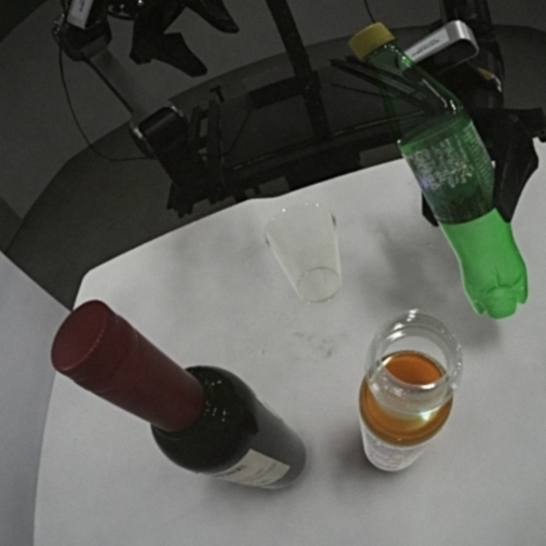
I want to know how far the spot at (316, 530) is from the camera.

Roughly 199 millimetres.

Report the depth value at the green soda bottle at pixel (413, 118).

It's about 171 millimetres away.

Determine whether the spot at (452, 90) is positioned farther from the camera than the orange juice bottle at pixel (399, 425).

yes

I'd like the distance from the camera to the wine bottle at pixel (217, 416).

Roughly 131 millimetres.

